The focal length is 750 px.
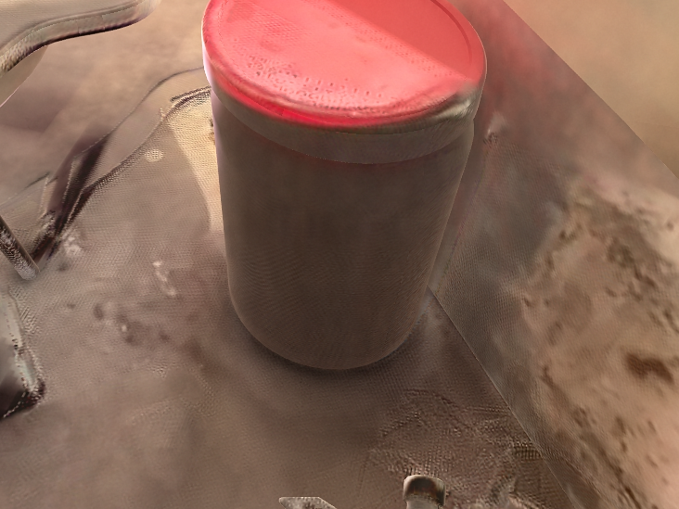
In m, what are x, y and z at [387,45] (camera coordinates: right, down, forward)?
(0.020, -0.087, 0.311)

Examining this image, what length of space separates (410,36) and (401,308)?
5.66 inches

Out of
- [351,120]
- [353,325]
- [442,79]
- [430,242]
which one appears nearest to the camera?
[351,120]

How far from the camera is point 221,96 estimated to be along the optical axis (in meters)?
0.298

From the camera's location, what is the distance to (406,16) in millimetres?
327

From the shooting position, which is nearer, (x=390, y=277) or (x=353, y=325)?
(x=390, y=277)

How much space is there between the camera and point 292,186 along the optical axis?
0.304m

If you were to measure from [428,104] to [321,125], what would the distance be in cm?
4.5

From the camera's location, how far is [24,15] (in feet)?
1.110

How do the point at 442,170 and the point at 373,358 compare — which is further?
the point at 373,358

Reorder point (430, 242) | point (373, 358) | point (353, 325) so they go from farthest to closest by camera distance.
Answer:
point (373, 358) > point (353, 325) > point (430, 242)

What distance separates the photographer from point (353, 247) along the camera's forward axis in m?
0.329

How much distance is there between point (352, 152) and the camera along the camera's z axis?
11.08 inches

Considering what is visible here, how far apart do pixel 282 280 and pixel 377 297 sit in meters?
0.047

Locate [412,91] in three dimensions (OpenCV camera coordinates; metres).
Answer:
(0.029, -0.064, 0.293)

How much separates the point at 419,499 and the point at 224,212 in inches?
7.81

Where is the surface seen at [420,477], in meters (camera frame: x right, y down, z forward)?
(0.025, 0.067, 0.225)

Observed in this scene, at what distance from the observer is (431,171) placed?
30.8cm

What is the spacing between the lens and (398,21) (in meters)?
0.323

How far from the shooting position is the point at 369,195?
0.302 m

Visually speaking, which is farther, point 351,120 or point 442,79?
point 442,79

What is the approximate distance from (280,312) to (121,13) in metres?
0.167

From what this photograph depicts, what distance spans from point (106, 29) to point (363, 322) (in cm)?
19.1
